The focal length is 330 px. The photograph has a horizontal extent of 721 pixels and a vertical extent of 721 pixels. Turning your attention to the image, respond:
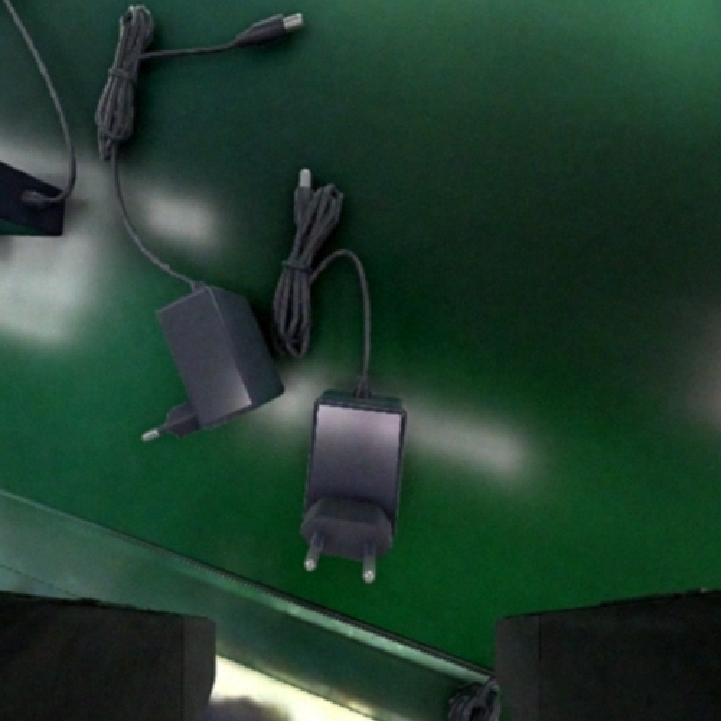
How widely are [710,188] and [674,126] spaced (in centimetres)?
3.2

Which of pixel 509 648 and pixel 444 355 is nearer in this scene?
pixel 509 648

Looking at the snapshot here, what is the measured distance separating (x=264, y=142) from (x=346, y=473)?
167mm

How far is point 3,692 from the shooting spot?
0.082ft

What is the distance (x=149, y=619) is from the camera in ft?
0.14

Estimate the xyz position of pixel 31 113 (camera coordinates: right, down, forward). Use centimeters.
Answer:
(-19.3, -14.4, 16.3)

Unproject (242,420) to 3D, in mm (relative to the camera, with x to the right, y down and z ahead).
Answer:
(-62, 30, 168)

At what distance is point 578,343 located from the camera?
0.513 ft

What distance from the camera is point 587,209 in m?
0.15

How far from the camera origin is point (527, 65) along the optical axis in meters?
0.15

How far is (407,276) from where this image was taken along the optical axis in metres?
0.16

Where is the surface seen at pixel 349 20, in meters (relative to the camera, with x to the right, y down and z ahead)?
(-0.006, -0.173, 0.151)

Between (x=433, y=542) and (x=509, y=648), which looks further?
(x=433, y=542)

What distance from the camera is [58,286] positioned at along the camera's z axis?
0.555 ft

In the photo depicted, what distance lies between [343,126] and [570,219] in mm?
117

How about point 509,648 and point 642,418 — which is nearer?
point 509,648

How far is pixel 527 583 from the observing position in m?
0.17

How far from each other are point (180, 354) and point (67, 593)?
0.16 metres

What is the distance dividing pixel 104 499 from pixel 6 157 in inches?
8.12

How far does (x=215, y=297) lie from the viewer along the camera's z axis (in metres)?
0.13

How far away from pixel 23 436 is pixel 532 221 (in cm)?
29.5
